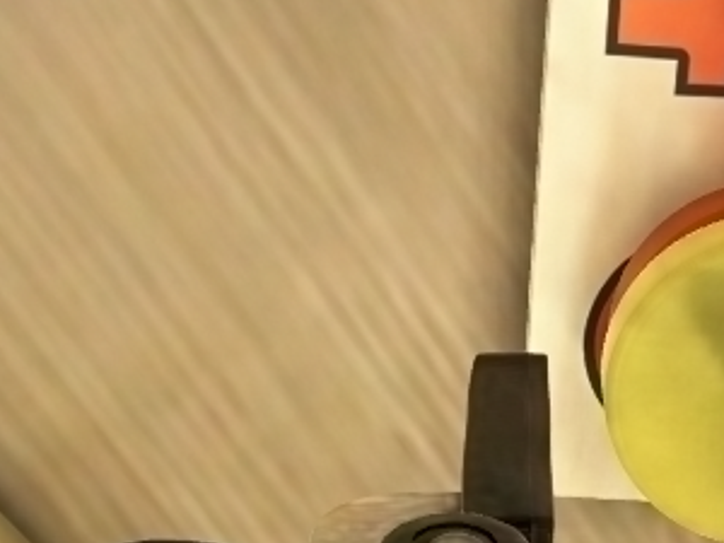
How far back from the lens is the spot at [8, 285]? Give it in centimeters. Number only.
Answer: 22.0
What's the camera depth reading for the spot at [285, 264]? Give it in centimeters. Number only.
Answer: 21.6
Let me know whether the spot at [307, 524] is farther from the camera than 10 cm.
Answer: Yep
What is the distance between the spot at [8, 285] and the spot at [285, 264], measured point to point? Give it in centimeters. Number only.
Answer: 3.5
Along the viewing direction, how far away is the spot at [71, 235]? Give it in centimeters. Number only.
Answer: 21.7
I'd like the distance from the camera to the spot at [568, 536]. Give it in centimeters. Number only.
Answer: 22.5
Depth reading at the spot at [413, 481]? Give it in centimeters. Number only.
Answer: 22.4
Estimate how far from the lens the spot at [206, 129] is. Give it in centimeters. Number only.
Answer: 21.1
